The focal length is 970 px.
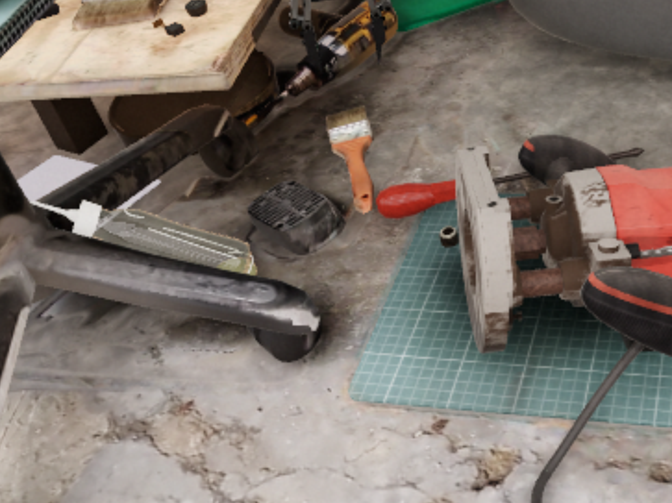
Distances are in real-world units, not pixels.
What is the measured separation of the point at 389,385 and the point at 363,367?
35mm

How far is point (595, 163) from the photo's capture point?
88.5cm

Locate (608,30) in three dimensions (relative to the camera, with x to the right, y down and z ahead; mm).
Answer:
(292, -236, 1022)

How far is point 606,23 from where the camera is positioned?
40.00 inches

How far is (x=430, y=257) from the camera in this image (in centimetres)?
93.6

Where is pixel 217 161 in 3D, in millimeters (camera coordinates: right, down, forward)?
(-130, -100, 1122)

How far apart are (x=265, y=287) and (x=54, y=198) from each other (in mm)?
251

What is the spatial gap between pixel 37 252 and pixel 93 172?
132 mm

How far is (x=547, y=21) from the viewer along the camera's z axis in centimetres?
108.3

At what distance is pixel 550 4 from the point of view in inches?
41.57

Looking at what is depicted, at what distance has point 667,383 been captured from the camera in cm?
74.6

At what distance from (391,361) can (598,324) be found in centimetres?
18.3

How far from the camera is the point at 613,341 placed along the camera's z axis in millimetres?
795

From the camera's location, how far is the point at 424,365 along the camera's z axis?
2.737 ft
